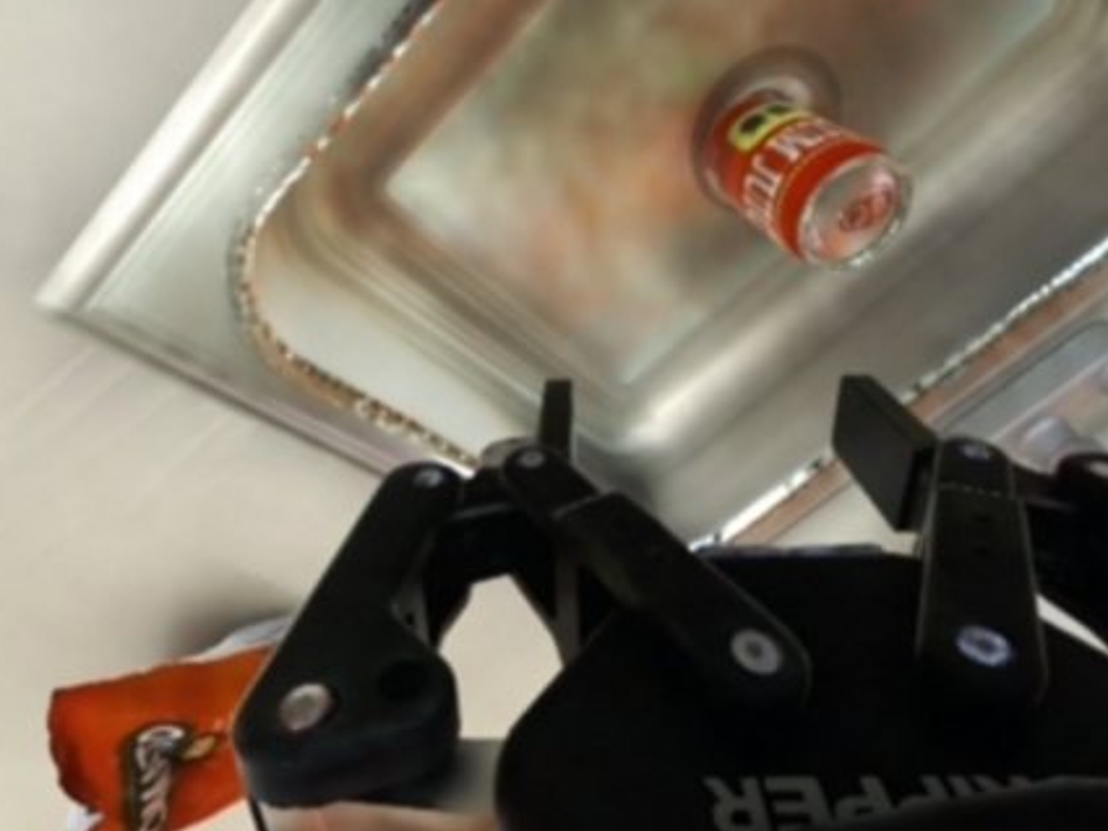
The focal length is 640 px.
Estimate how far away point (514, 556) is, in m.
0.118
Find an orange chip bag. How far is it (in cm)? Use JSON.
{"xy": [165, 754], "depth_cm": 28.1}
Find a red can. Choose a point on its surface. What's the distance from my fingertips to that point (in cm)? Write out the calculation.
Where the fingertips would meet: at (702, 400), depth: about 17.0 cm
Red can: at (838, 222), depth: about 27.7 cm
Forward = object depth - fingertip depth = 27.7 - 17.0 = 10.7 cm
Right of the fingertips: about 8.3 cm
Down from the fingertips: about -7.3 cm
Total distance = sqrt(forward^2 + right^2 + down^2) = sqrt(10.7^2 + 8.3^2 + (-7.3)^2) = 15.4 cm
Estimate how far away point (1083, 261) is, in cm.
32.3
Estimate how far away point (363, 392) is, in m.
0.264
